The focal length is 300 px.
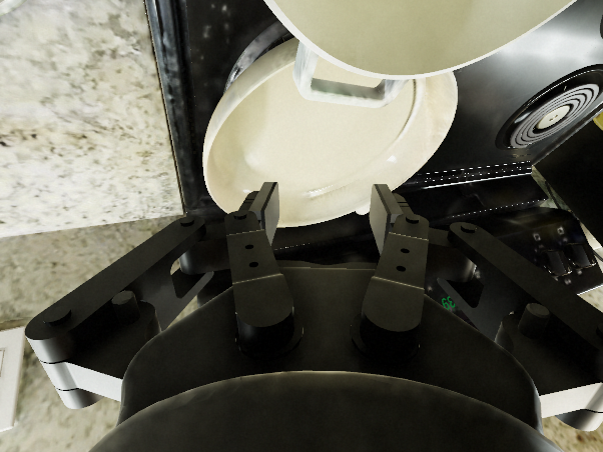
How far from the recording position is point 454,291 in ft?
0.354

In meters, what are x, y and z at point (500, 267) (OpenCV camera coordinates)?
(0.058, 0.012, 0.087)

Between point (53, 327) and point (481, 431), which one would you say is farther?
point (53, 327)

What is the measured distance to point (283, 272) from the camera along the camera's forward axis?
88mm

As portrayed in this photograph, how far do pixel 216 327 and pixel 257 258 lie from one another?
2.1cm

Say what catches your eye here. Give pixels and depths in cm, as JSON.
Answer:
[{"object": "range knob", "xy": [553, 261], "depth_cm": 53.9}]

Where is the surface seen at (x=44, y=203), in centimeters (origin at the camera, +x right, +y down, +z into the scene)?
(-36.6, -3.4, 44.2)

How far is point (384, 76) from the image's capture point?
0.581 ft

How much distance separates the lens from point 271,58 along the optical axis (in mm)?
224

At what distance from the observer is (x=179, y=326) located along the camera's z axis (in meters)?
0.071

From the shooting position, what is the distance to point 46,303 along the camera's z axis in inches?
17.74

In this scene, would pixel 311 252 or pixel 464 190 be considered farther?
pixel 464 190

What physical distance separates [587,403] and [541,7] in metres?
0.224

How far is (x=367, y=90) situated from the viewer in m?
0.211

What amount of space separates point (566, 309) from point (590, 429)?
0.090ft

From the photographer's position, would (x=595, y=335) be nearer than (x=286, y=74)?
Yes

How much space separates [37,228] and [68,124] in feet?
0.769

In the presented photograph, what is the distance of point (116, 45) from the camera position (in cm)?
28.6
